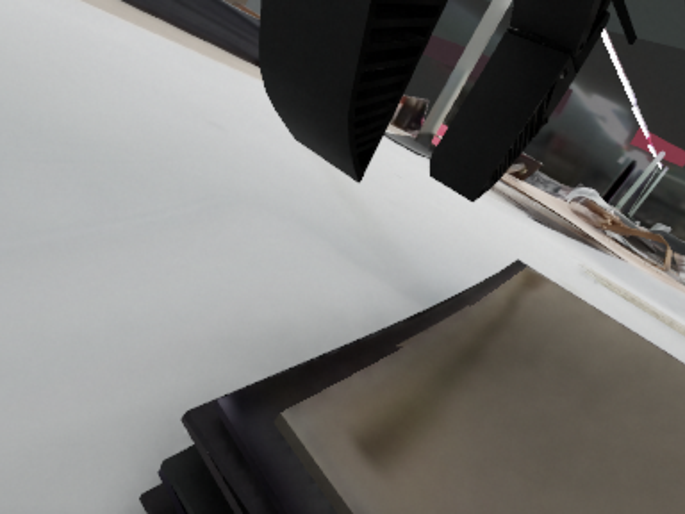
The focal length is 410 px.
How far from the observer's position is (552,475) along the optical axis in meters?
0.074

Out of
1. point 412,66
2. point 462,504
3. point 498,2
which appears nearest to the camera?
point 462,504

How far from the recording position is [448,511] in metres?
0.055

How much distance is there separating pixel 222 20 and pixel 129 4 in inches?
8.33

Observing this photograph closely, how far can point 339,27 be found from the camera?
0.220 feet

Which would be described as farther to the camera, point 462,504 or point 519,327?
point 519,327

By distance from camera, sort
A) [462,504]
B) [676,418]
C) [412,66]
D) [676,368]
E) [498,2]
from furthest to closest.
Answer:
[498,2]
[676,368]
[676,418]
[412,66]
[462,504]

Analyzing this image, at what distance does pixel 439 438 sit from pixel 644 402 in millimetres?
92

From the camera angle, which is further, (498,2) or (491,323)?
(498,2)

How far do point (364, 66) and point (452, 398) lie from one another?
64mm

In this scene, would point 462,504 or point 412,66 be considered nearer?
point 462,504

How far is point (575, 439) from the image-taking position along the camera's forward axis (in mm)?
89

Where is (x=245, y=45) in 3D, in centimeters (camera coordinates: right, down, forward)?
(-25.6, -55.7, 106.8)

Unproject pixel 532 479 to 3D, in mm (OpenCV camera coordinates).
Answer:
(33, 39, 71)

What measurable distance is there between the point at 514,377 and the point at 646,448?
3.5 cm

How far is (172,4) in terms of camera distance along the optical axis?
95.3 cm

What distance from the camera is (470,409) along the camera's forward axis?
80mm

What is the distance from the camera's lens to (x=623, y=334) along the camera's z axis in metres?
0.164

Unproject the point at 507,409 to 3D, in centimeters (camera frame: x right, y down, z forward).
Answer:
(3.6, 3.3, 8.7)

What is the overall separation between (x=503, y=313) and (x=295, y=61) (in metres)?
0.105

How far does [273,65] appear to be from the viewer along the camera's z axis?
82 mm

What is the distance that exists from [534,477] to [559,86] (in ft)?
0.473

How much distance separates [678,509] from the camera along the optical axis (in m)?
0.083
